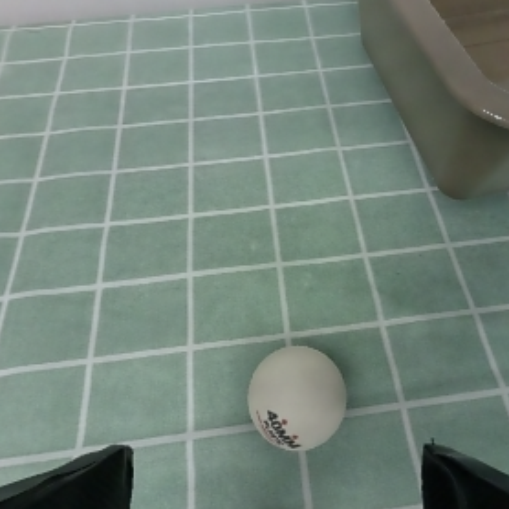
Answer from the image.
Q: open gripper how much for the white table tennis ball @ (290, 387)?
A: 3.8 centimetres
Q: Distance of the white table tennis ball @ (290, 387) from the lens?
A: 13.5 centimetres
